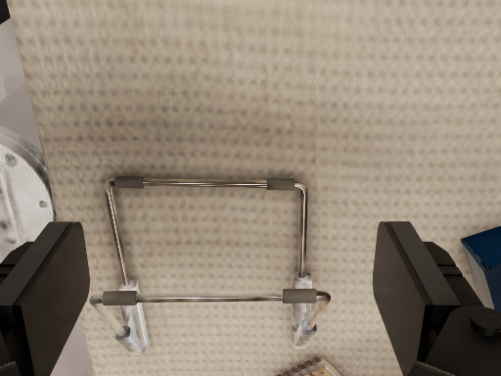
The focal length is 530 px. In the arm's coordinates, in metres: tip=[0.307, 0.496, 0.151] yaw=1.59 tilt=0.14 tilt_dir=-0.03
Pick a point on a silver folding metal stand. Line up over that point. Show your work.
Silver folding metal stand: at (131, 311)
Going straight down, the gripper lands at: (245, 22)
Offset right in the image ≈ -0.095 m
Offset up in the image ≈ -0.234 m
Image right, in the arm's axes = (cos(yaw), sin(yaw)) = (cos(1.59), sin(1.59)) = (-0.019, 1.000)
Image up, in the arm's axes = (-sin(yaw), cos(yaw)) = (-1.000, -0.019)
Move = offset right · image right + offset up · image up = -0.095 · (-0.019, 1.000) + (-0.234) · (-1.000, -0.019) = (0.236, -0.091) m
Target = tip + move = (0.307, 0.496) + (0.236, -0.091) = (0.543, 0.405) m
Length of the move = √(0.236² + (-0.091)²) = 0.253 m
Lined up to begin with (within 0.02 m)? 0.253 ≥ 0.02, so no
